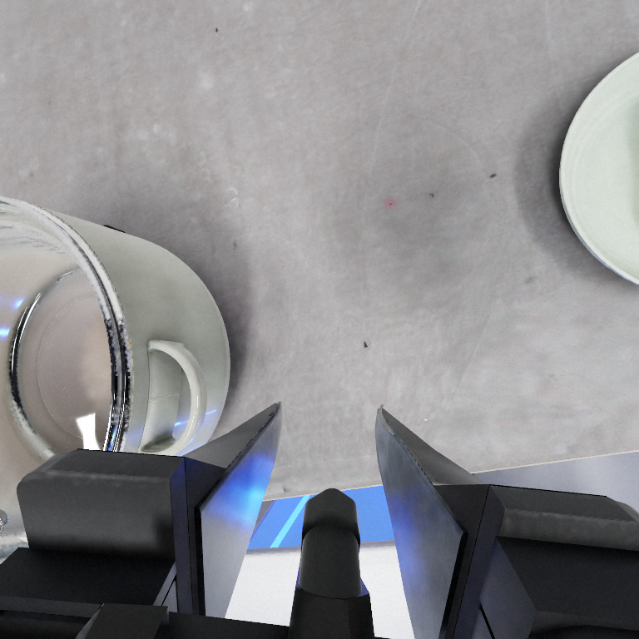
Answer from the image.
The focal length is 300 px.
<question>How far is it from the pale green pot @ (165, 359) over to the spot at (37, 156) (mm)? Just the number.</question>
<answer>366</answer>
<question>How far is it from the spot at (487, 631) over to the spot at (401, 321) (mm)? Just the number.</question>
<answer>230</answer>
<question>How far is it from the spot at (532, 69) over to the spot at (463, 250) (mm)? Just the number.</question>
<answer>165</answer>
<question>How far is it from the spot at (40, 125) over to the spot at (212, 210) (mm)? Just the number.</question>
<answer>260</answer>
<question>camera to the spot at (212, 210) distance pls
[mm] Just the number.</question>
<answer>311</answer>
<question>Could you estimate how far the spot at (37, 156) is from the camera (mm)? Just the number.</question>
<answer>359</answer>
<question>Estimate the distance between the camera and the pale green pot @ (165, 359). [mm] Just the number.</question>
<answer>191</answer>
